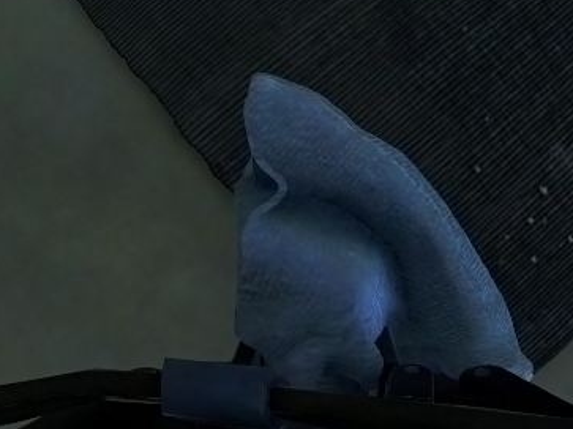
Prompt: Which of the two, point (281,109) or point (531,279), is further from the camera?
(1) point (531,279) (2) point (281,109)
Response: 1

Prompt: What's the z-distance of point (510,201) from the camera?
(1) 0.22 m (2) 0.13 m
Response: 1

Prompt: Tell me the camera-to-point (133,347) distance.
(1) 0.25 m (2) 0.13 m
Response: 1

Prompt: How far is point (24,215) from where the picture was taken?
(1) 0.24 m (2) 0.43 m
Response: 1

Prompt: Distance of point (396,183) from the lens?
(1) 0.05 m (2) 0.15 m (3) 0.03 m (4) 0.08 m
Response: 2

